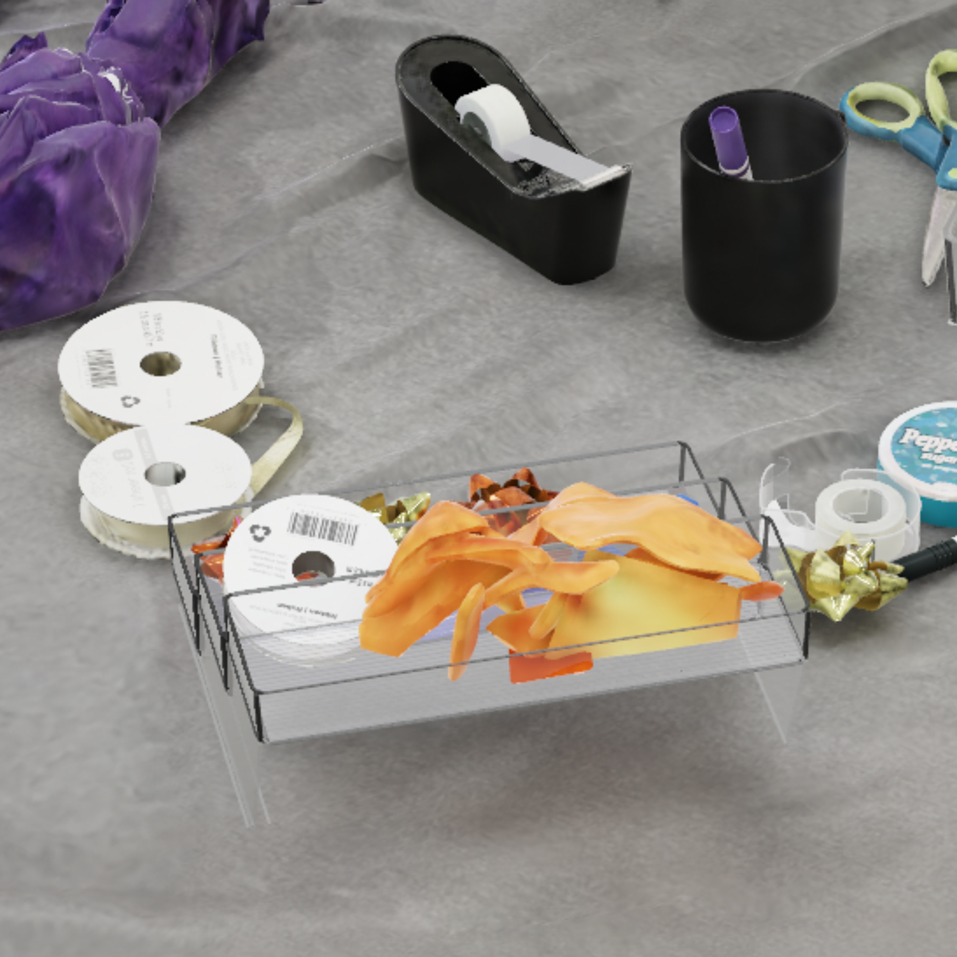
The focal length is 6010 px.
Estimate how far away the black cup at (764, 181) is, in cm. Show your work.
Physical size ~ 12.7 cm
Edges: (764, 89), (764, 342)
Size in pixels = 342 - 89 = 253 px
Distance = focal length * physical size / size in pixels = 6010 * 12.7 / 253 = 301.7 cm
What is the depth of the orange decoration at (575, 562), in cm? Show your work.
Physical size ~ 17.4 cm
Edges: (366, 594), (750, 536)
Size in pixels = sqrt((750 - 366)**2 + (594 - 536)**2) = 388 px
Distance = focal length * physical size / size in pixels = 6010 * 17.4 / 388 = 269.5 cm
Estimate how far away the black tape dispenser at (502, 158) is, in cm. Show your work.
Physical size ~ 15.5 cm
Edges: (395, 69), (617, 255)
Size in pixels = sqrt((617 - 395)**2 + (255 - 69)**2) = 290 px
Distance = focal length * physical size / size in pixels = 6010 * 15.5 / 290 = 321.2 cm
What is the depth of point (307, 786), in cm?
273.4
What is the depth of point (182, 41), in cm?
312.3
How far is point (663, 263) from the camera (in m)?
3.064
